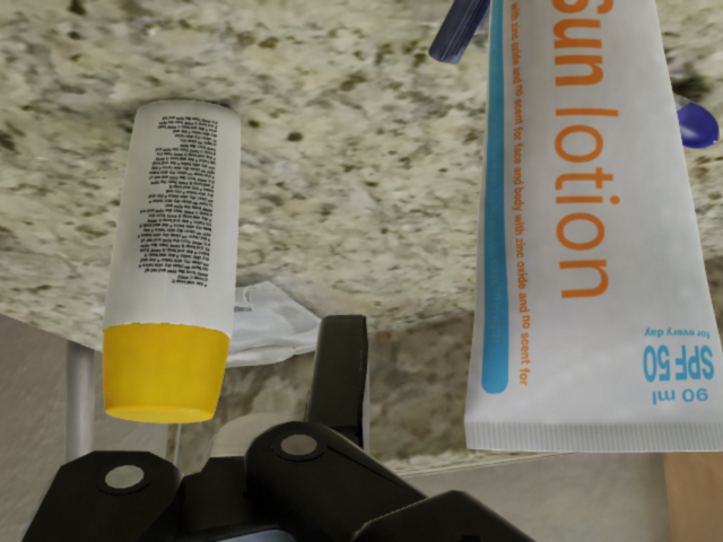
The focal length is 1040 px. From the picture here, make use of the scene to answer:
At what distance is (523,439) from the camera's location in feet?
0.656

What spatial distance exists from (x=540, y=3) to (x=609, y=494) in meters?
0.335

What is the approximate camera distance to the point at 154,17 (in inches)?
13.10

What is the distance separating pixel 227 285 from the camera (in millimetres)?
352

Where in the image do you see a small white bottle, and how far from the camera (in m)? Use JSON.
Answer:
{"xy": [190, 279], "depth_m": 0.346}

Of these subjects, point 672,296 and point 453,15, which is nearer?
point 672,296

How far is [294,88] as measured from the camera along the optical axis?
0.368 meters

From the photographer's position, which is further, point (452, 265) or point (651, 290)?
point (452, 265)

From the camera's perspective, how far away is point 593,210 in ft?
0.680

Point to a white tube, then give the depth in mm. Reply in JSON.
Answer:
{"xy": [580, 191], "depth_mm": 209}

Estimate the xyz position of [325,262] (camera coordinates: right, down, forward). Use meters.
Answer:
(-0.017, -0.004, 0.504)

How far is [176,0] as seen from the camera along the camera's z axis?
0.325m

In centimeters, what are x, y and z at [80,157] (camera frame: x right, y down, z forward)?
(-11.1, -4.5, 41.5)

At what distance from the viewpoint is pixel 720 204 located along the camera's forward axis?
0.443 meters

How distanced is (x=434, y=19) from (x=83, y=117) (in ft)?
0.462

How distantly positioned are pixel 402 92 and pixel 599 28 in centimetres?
15.3

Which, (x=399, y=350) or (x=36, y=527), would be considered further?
(x=399, y=350)

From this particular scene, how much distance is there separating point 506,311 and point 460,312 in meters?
0.358

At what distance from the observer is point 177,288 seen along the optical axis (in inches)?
13.53
